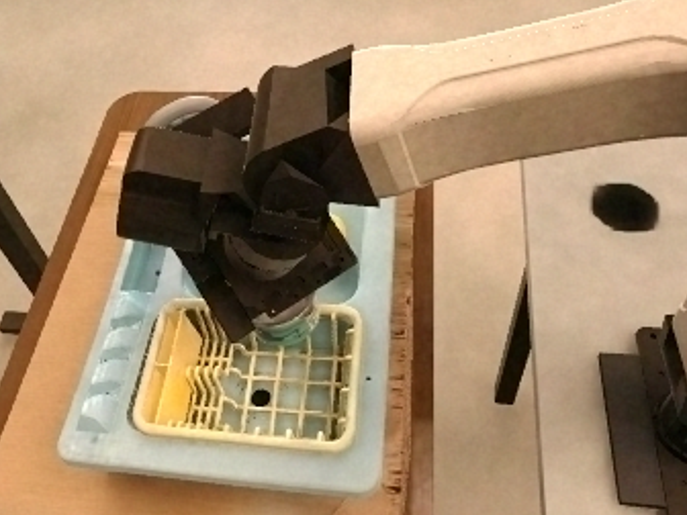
Tell me the distance from the viewpoint to the yellow dish rack at <174, 389>. No need to be exact. Answer in a sentence.
From where the picture was taken, the yellow dish rack at <174, 389> is about 0.62 m away.

How far from the camera would you say point <665, 5> is? No need to be exact. Answer in a sentence.
The camera sees point <665, 5> at a depth of 0.32 m.

What distance is point <409, 99> from the camera at? No need to be exact. Answer in a sentence.
Looking through the camera, point <409, 99> is about 0.34 m away.

What's the straight distance from point <553, 395> over to the yellow dish rack at <174, 389>? No need to be exact. Answer in a sentence.
The estimated distance from the yellow dish rack at <174, 389> to point <553, 395> is 0.35 m.

